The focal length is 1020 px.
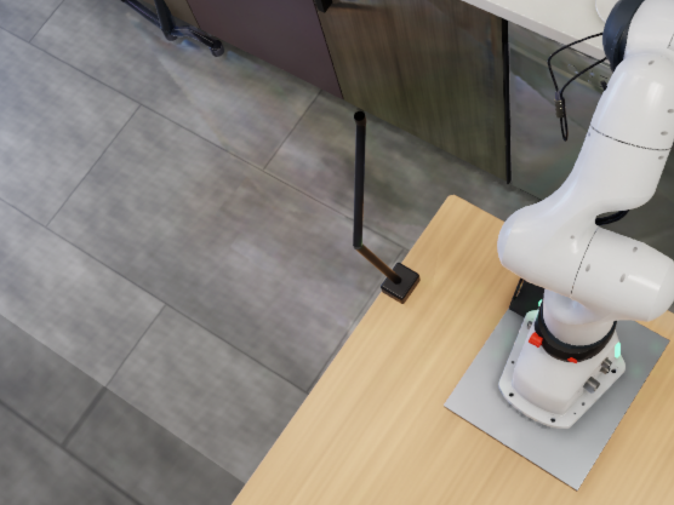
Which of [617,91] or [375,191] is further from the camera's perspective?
[375,191]

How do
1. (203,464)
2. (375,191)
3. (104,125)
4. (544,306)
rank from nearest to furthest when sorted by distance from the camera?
1. (544,306)
2. (203,464)
3. (375,191)
4. (104,125)

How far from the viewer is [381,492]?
5.735ft

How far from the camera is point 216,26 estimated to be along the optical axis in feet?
9.724

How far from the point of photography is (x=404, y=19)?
2.279 metres

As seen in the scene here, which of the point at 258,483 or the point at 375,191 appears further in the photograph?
the point at 375,191

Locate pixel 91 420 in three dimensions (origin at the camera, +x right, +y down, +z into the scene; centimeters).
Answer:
(-66.2, 45.4, 274.5)

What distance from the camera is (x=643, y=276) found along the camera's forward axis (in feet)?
4.564

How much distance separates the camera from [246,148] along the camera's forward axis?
299.3 centimetres

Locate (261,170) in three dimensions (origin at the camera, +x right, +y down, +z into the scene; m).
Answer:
(-0.219, -0.239, 2.956)

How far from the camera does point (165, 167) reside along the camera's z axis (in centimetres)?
301.3

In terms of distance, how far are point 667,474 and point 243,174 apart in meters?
1.622

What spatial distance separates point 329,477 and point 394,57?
1115mm

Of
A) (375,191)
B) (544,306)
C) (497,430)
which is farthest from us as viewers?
(375,191)

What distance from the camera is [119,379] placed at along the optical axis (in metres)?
2.777

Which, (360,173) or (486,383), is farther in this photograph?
(486,383)

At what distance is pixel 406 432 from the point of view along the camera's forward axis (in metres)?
1.780

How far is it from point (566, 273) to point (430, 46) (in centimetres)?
102.1

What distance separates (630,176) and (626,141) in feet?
0.158

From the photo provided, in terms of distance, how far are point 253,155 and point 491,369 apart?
138.6 centimetres

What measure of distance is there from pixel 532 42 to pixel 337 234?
0.971 metres

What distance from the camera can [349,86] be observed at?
277.3 cm

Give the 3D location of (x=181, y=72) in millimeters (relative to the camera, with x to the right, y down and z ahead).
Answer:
(-480, -556, 3137)
